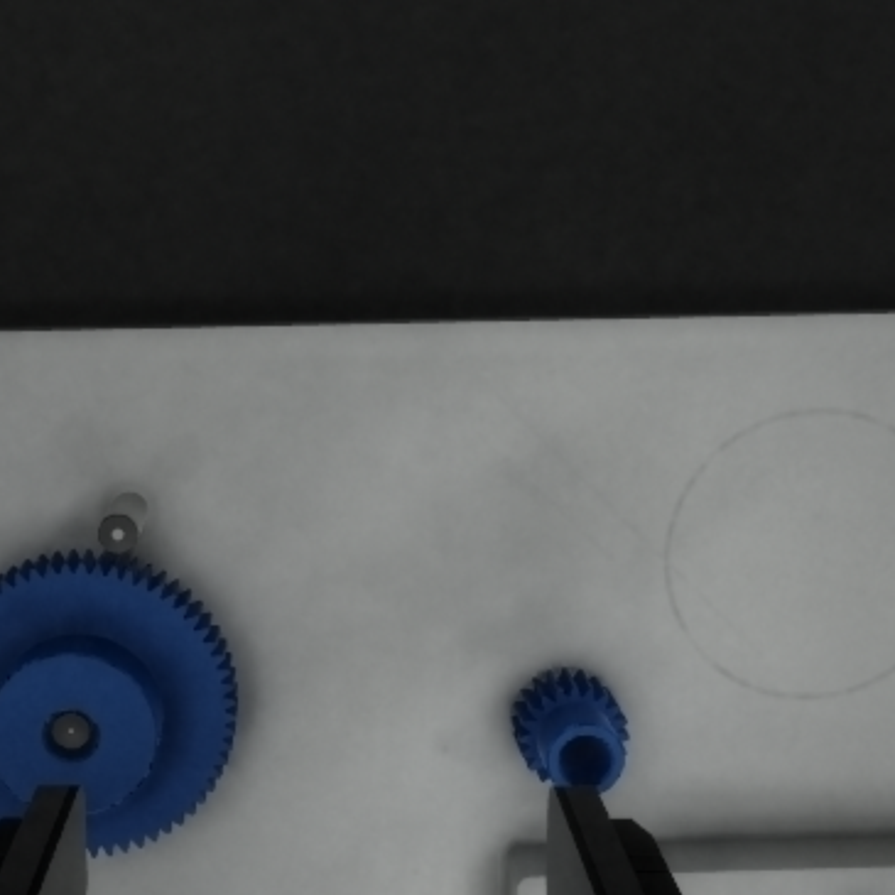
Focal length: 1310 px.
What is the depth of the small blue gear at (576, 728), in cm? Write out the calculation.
Actual size ~ 2.3 cm
Edges: (517, 715), (629, 740)
Size in pixels = sqrt((629 - 517)**2 + (740 - 715)**2) = 115 px
Distance from the camera = focal length * actual size / size in pixels = 1310 * 2.3 / 115 = 26.2 cm
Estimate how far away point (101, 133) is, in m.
0.263
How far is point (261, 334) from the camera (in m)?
0.262
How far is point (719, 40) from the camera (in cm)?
26.3
